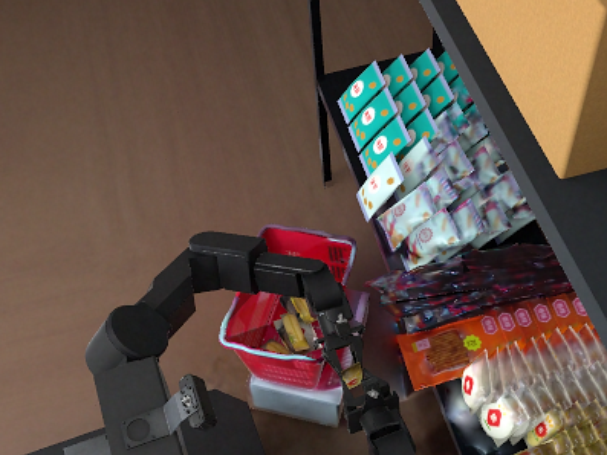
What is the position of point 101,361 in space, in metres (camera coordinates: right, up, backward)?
(-0.362, -0.240, -1.554)

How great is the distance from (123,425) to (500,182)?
100.9 cm

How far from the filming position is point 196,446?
6.434ft

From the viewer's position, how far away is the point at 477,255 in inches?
71.49

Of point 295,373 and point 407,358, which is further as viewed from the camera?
point 295,373

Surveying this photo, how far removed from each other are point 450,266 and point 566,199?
0.886 metres

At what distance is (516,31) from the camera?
1.000 m

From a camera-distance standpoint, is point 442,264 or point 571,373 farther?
point 442,264

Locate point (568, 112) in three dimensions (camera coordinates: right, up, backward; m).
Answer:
(0.274, 0.120, -0.916)

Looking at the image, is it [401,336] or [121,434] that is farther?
[401,336]

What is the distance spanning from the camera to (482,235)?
1.908 meters

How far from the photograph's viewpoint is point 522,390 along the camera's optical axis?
5.567 feet

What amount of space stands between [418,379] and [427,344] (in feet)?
0.269

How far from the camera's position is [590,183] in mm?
977

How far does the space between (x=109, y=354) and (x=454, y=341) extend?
71.7 cm

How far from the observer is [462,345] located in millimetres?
1814

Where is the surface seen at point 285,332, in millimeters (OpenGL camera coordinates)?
(-47, -266, -2212)

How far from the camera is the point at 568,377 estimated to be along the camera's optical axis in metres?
1.704

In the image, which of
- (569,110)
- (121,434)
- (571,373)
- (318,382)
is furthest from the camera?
(318,382)

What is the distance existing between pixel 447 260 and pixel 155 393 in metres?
0.698

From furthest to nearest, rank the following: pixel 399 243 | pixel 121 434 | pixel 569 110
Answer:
pixel 399 243 > pixel 121 434 > pixel 569 110

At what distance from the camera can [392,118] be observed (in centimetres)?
215.6

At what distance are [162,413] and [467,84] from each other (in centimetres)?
73.9
